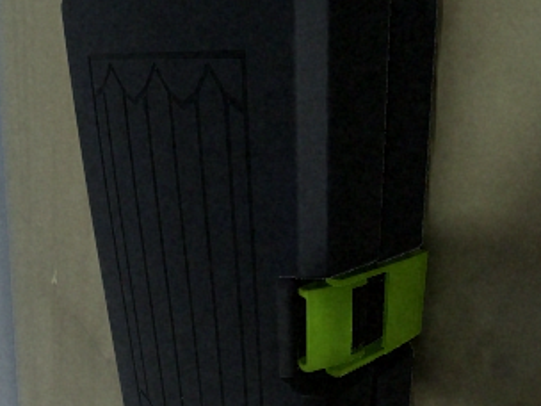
* **distance between the black tool case at (262,107) and pixel (232,284) (centimeters):** 6.2
* **closer one (pixel (467,82), pixel (331,148)):** pixel (331,148)
* **camera-to-black tool case at (262,107) distance (centimeters):** 15.2
* **pixel (467,82) ↔ pixel (253,284) distance (centimeters):** 9.8
* **pixel (492,121) to pixel (331,148) dist (centimeters):** 6.2
* **viewer distance to pixel (253,127) (centimeters):** 15.6
* **viewer distance to pixel (232,284) (centimeters):** 17.9
* **pixel (253,127) ↔ pixel (301,248) distance (centimeters):** 3.8
